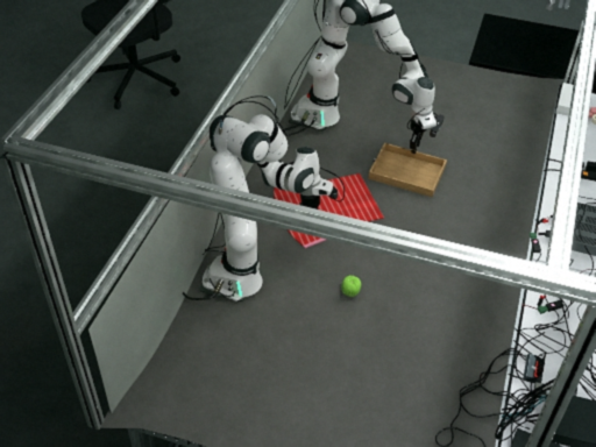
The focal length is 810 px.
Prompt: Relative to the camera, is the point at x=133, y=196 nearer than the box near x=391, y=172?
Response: no

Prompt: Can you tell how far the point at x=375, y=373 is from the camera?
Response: 9.2 ft

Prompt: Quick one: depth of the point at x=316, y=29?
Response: 13.3 ft

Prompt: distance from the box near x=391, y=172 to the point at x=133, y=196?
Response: 5.3 ft

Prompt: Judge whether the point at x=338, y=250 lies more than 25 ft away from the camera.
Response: no

